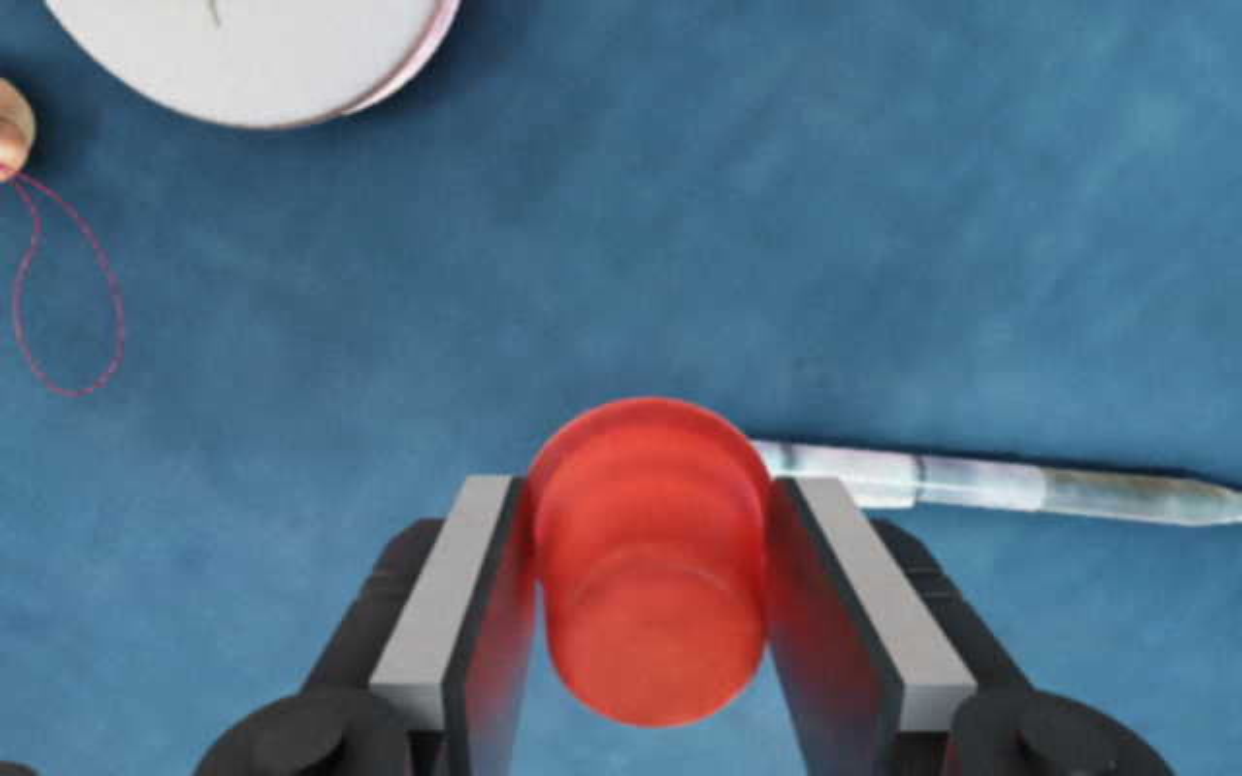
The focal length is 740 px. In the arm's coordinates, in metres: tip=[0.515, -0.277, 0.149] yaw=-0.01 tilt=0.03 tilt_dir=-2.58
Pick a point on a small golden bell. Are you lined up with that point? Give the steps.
Small golden bell: pixel (14, 107)
Spot straight below the gripper: (646, 364)
Gap right in the picture: about -0.117 m
Gap up in the picture: about 0.053 m
Picture right, in the arm's axes = (cos(yaw), sin(yaw)) = (cos(-0.01), sin(-0.01)) = (1.000, -0.010)
Picture up, in the arm's axes = (-sin(yaw), cos(yaw)) = (0.010, 1.000)
Move = gap right * picture right + gap up * picture up = -0.117 * (1.000, -0.010) + 0.053 * (0.010, 1.000) = (-0.116, 0.054) m
Target = tip + move = (0.515, -0.277) + (-0.116, 0.054) = (0.399, -0.223) m
Length of the move = sqrt((-0.116)^2 + 0.054^2) = 0.128 m
Lined up (within 0.02 m)? 0.128 >= 0.02, so no
